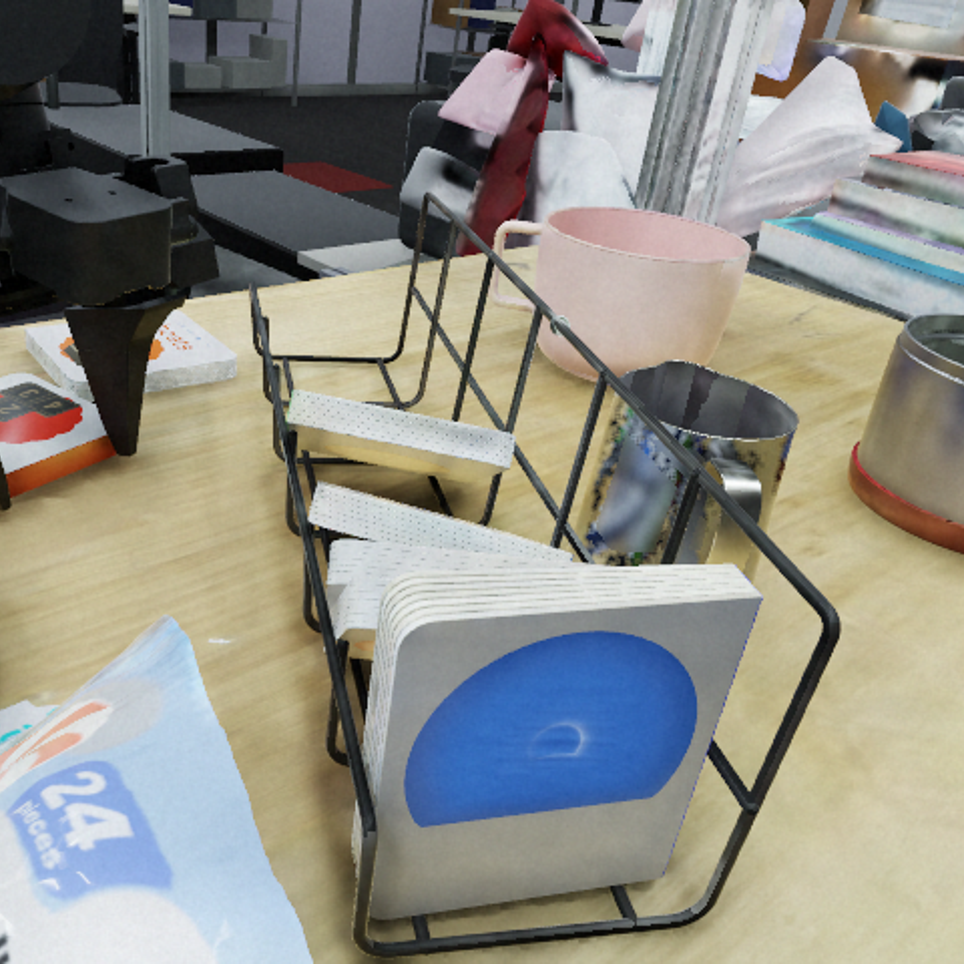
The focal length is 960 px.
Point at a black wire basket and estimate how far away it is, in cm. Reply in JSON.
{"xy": [820, 601], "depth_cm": 21.4}
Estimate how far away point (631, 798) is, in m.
0.249
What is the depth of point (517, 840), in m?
0.247
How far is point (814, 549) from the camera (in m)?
0.448
